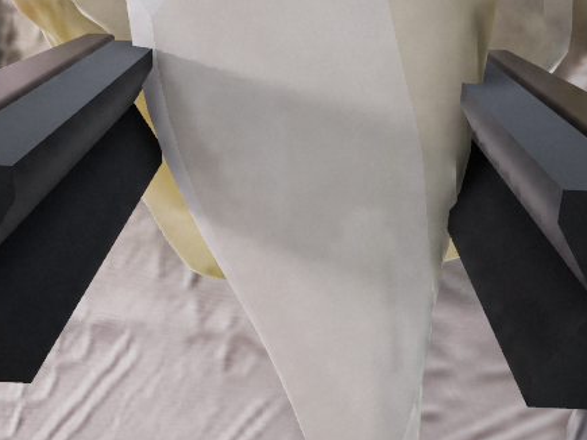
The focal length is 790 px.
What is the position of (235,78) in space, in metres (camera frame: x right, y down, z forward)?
(-0.008, -0.020, 0.113)

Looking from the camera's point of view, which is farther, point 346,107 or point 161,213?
point 161,213

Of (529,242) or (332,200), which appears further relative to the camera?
(332,200)

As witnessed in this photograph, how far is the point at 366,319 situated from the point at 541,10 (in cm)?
8.5

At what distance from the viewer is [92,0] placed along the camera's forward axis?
161mm

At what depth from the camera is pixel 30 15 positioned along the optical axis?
0.18 meters

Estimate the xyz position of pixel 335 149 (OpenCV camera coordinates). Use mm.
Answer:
(6, -10, 110)

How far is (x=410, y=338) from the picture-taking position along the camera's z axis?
11.2 centimetres

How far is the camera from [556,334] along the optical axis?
6.8 centimetres

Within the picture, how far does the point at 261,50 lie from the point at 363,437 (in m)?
0.06

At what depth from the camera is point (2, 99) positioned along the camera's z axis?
0.08m

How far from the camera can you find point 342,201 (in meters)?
0.11

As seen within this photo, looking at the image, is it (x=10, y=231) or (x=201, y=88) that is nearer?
(x=10, y=231)

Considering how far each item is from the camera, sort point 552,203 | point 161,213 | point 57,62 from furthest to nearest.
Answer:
1. point 161,213
2. point 57,62
3. point 552,203

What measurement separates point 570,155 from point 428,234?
0.125 feet

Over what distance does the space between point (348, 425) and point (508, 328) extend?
4.8 cm

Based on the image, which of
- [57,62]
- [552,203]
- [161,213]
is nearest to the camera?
[552,203]

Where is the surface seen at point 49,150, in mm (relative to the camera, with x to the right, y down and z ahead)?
(-22, -6, 71)

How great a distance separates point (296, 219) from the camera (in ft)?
0.38

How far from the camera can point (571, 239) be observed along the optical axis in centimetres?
6.3

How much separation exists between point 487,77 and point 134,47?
2.05 inches

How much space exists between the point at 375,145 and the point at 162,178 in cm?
10.3

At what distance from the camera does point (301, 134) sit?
0.364 ft
